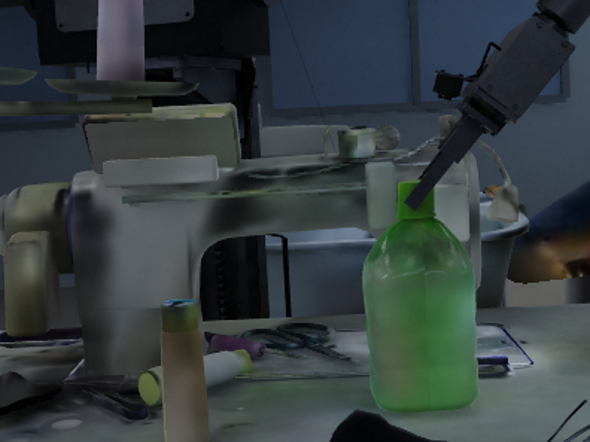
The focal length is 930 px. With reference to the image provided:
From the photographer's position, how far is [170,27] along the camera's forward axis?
1.252 m

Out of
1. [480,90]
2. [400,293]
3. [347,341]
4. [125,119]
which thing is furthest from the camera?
[347,341]

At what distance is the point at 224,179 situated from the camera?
0.985 m

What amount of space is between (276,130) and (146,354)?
5.297 feet

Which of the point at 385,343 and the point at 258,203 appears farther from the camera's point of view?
the point at 258,203

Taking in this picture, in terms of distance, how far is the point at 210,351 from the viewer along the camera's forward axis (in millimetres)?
1075

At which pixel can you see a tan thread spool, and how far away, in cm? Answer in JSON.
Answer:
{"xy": [178, 314], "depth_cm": 74.7}

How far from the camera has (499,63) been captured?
0.743m

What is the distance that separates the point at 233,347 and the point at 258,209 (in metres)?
0.169

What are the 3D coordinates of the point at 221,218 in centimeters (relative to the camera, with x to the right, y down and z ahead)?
(-7.8, -0.3, 98.8)

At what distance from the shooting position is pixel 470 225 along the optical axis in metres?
0.991

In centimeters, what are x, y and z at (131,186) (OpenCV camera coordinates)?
(-17.4, -3.7, 98.9)

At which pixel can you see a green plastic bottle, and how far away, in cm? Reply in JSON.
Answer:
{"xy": [408, 363], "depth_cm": 82.0}

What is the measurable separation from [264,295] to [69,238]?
2.010 ft

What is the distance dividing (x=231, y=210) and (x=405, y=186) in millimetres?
230

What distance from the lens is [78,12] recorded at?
1.291 m

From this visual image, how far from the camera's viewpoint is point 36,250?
940 mm

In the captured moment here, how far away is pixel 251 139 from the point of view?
4.980ft

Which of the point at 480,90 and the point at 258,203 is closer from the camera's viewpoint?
the point at 480,90
